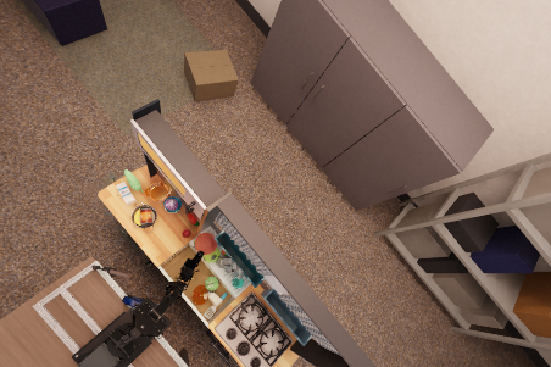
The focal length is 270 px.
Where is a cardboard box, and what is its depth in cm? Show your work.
Position in the image: (212, 82)
Opposite edges: (185, 78), (235, 71)
Size in pixels = sqrt((235 - 185)^2 + (78 - 71)^2) = 50 px
True size: about 35.3 cm
Distance = focal length * true size / size in pixels = 270 * 35.3 / 50 = 190.6 cm
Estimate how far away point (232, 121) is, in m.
2.00
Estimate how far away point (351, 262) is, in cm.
201.8
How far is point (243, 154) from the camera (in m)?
1.96
